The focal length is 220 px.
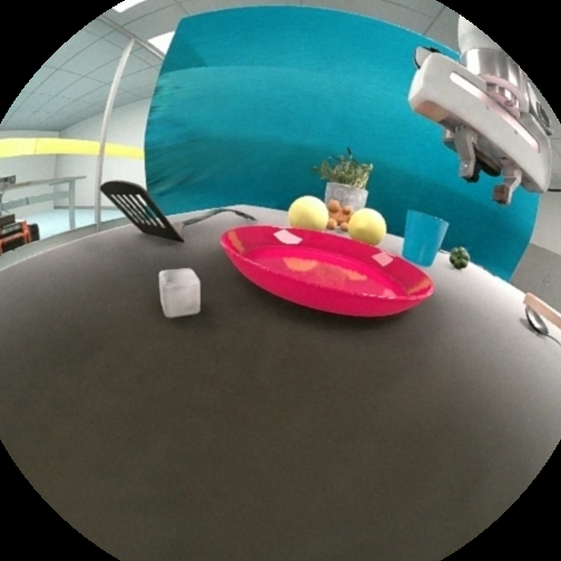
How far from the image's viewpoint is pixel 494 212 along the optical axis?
629mm

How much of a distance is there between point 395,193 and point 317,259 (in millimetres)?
702

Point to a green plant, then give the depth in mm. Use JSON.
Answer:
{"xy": [351, 180], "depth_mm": 575}

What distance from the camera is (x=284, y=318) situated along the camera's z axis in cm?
11.5

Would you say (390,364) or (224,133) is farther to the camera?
(224,133)

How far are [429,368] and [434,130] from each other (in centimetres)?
93.6

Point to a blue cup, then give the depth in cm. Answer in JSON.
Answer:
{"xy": [420, 243], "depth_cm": 30.2}

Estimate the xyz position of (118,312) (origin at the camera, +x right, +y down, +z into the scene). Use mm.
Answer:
(-81, 16, 90)

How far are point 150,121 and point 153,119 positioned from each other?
0.014m

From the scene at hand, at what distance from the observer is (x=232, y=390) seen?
0.219ft

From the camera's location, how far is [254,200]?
2.712 feet

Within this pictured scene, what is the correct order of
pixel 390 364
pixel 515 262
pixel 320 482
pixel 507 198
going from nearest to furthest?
pixel 320 482 < pixel 390 364 < pixel 507 198 < pixel 515 262

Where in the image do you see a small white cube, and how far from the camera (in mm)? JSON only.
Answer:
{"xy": [181, 293], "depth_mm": 94}

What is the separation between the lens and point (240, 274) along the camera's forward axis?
0.162 meters

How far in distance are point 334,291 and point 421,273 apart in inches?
5.08

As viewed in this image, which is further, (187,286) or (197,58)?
(197,58)

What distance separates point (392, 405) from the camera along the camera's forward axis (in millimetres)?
66

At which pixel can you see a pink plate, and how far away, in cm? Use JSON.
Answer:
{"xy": [385, 279], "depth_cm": 19.9}

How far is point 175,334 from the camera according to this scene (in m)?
0.087

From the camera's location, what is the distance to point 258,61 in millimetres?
550

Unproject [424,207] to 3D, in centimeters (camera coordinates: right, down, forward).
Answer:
(56.9, -28.9, 71.6)
